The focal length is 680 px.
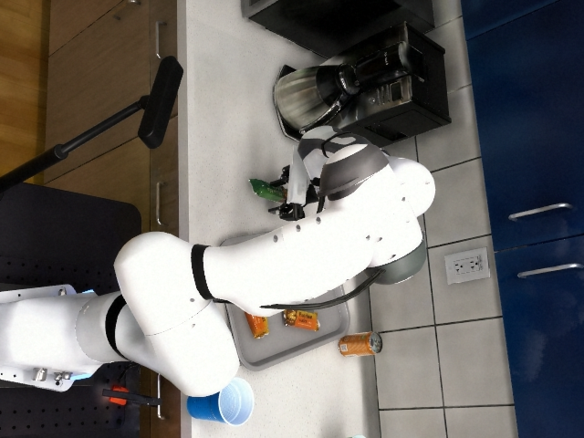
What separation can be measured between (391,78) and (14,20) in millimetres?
1337

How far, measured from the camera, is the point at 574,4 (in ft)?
4.026

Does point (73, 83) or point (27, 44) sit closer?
point (73, 83)

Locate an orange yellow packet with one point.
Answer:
(289,317)

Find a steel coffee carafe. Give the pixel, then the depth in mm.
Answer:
(309,106), 1719 mm

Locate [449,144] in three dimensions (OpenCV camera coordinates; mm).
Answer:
(415, -196, 1797)

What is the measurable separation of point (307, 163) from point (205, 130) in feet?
1.059

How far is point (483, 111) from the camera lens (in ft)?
4.340

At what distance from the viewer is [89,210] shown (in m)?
1.357

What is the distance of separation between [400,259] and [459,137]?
34.82 inches

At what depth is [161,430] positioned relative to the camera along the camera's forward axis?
149.9cm

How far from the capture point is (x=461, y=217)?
5.704 feet

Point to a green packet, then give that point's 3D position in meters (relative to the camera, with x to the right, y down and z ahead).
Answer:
[262,187], at (-0.071, -0.075, 1.632)

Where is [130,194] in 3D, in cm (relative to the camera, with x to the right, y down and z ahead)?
(-41.1, -6.1, 173.0)

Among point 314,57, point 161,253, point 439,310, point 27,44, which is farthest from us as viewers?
point 27,44

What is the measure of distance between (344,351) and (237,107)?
675mm

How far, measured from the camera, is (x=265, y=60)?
1.797m

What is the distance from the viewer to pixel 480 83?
1.337m

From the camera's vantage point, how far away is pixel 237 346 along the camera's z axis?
1490 mm

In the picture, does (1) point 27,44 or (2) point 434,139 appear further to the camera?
(1) point 27,44
